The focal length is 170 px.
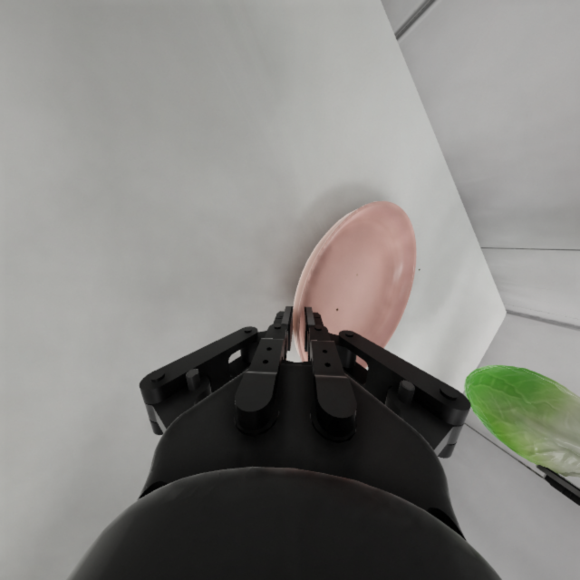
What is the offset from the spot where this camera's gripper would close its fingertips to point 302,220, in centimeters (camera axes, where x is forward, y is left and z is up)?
(1.8, -0.5, 9.5)

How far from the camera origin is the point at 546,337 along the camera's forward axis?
52.7cm

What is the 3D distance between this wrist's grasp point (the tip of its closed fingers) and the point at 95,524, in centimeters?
26.5

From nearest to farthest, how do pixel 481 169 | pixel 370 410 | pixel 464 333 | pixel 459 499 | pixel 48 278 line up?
pixel 370 410, pixel 48 278, pixel 481 169, pixel 464 333, pixel 459 499

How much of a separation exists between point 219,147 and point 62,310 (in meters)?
0.153

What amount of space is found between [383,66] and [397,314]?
0.904 ft

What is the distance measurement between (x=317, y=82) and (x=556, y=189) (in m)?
0.329

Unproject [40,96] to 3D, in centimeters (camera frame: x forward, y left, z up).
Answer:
(8.7, 12.8, 10.0)

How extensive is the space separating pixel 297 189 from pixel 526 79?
0.229m

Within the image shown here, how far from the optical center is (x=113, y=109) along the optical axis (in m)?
0.098

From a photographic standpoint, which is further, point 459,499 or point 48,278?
point 459,499

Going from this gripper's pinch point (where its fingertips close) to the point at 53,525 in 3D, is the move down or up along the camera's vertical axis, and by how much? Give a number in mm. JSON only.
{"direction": "down", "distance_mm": 169}

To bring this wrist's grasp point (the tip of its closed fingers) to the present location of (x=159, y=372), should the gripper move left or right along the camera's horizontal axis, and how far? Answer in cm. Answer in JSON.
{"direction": "left", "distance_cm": 6.3}

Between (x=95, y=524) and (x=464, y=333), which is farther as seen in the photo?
(x=464, y=333)

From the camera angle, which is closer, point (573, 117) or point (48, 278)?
point (48, 278)

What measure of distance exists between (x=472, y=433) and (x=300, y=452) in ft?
2.965

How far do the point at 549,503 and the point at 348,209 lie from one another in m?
0.904

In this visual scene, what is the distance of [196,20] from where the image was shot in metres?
0.104

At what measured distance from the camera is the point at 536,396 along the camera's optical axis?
0.586ft

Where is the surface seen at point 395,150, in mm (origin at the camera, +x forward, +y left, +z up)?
(197, -123, 162)

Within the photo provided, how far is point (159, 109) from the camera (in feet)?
0.349

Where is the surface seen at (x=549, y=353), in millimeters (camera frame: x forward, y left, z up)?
(511, -786, -193)

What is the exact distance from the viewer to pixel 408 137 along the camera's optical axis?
0.655 ft

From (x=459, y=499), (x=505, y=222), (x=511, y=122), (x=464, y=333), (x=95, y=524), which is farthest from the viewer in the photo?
(x=459, y=499)

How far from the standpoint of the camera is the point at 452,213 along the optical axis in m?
0.283

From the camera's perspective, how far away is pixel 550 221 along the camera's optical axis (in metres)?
0.254

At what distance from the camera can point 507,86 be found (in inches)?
6.35
